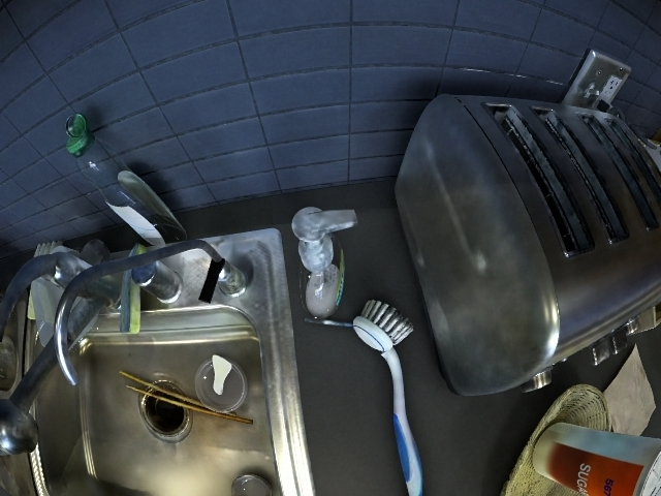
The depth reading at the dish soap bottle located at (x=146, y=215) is two hundred ninety millimetres.
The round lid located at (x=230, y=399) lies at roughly four hundred ten millimetres from the camera.
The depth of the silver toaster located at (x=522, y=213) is one hundred fifty millimetres.
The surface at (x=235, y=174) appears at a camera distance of three hundred sixty-two millimetres.
